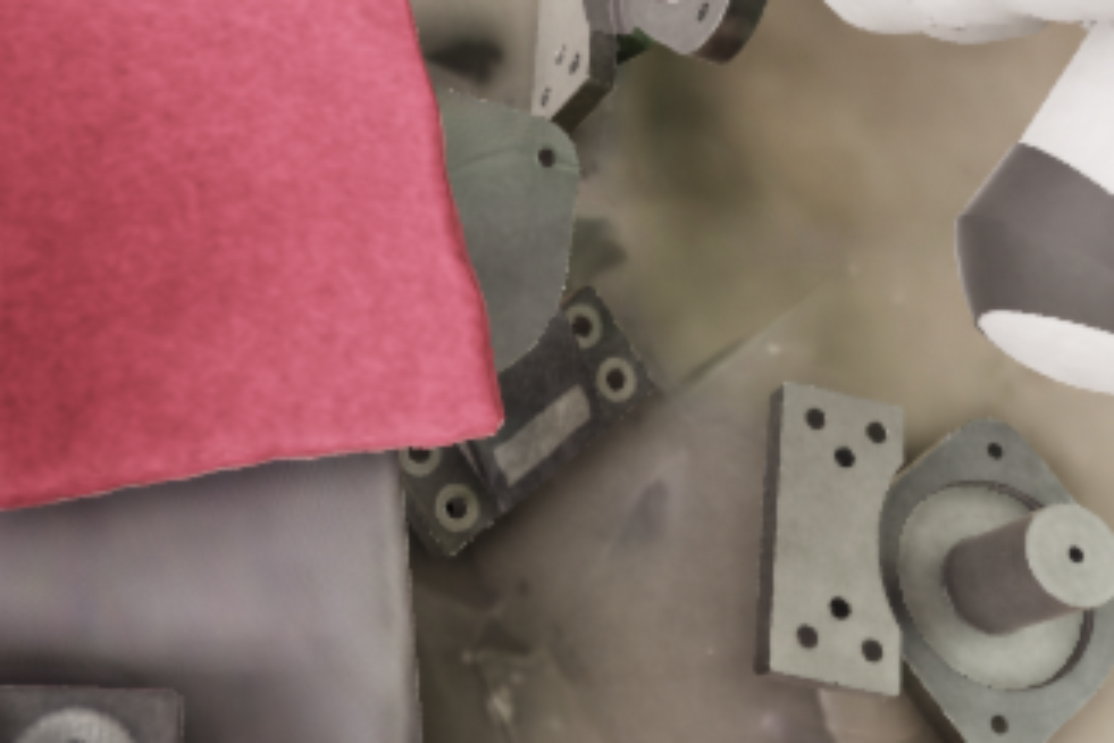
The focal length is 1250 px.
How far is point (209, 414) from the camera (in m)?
0.263
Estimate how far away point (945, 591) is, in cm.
62.7
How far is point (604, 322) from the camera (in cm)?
62.5
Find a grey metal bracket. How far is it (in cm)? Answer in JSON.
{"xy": [941, 574], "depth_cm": 63.0}
